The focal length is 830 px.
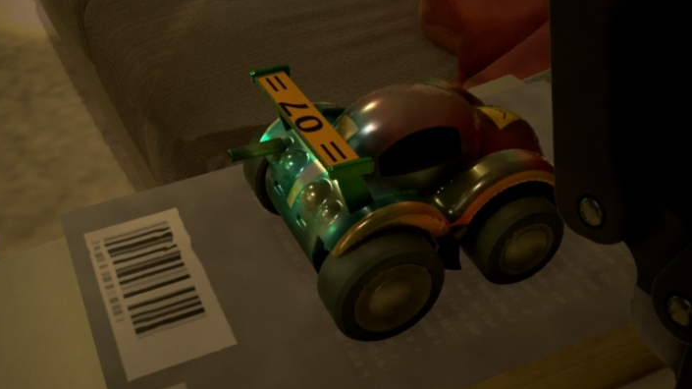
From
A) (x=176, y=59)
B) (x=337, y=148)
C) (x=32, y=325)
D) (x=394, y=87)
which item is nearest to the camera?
(x=337, y=148)

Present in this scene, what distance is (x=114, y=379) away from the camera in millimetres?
195

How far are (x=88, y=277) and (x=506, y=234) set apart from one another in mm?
111

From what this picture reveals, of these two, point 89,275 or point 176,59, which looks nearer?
point 89,275

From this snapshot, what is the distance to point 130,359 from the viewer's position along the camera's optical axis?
0.20 meters

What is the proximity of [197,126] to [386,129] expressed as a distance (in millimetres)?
815

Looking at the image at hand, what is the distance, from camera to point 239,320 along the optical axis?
0.683 ft

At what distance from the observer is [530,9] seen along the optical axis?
3.318ft

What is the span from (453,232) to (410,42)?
935 mm

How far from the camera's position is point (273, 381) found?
19.3 cm

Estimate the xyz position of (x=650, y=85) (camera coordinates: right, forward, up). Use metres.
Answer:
(0.047, 0.130, 0.017)

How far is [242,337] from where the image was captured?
0.669 feet

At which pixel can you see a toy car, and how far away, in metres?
(401, 179), 0.199 metres

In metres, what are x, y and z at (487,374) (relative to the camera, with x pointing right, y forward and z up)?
(0.033, 0.192, -0.042)

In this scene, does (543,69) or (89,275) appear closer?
(89,275)

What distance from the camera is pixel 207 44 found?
112.6cm

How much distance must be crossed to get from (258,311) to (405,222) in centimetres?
4.8

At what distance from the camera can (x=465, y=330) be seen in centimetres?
20.3
